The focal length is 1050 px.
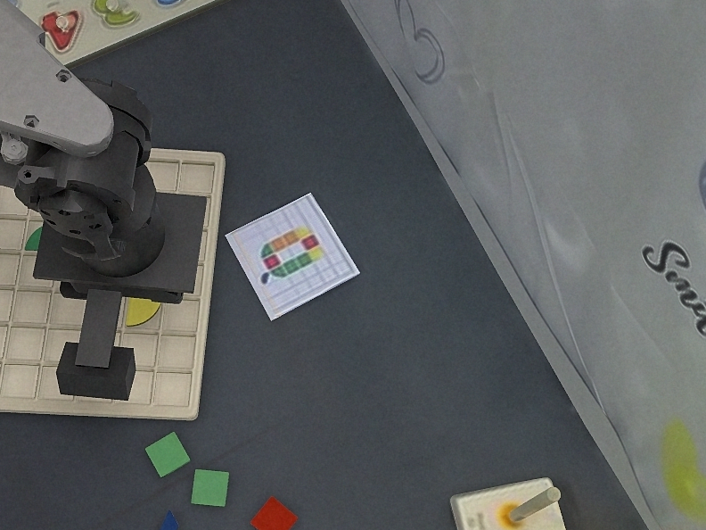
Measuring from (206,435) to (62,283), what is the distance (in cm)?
16.9

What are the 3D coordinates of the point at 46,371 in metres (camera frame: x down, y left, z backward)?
(0.080, 0.230, -0.788)

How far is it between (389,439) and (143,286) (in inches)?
9.23

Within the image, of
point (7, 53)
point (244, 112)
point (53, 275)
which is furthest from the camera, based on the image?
point (244, 112)

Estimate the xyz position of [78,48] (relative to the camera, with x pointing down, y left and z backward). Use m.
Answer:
(-0.181, 0.230, -0.878)

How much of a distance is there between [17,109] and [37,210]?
0.194 ft

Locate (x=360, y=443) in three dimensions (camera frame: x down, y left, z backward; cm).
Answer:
(13.3, -0.6, -78.9)

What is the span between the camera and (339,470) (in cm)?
78.1

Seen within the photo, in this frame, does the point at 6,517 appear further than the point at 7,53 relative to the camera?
Yes

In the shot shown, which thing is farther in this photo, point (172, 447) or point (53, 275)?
point (172, 447)

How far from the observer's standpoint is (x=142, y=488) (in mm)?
770

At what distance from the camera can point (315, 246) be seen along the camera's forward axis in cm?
83.7

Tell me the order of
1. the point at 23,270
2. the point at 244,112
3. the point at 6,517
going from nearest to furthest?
the point at 6,517
the point at 23,270
the point at 244,112

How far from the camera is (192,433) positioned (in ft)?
2.576

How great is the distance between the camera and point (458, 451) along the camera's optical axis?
791mm

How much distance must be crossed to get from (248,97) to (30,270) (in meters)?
0.227

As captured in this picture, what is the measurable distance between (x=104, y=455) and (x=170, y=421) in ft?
0.175

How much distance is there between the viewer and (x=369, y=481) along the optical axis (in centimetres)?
78.0

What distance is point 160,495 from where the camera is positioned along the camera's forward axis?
769 mm

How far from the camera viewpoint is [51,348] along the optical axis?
0.794 meters

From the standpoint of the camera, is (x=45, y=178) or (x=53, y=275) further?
(x=53, y=275)

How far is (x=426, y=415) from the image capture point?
79.8cm

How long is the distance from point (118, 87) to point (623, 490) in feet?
1.573
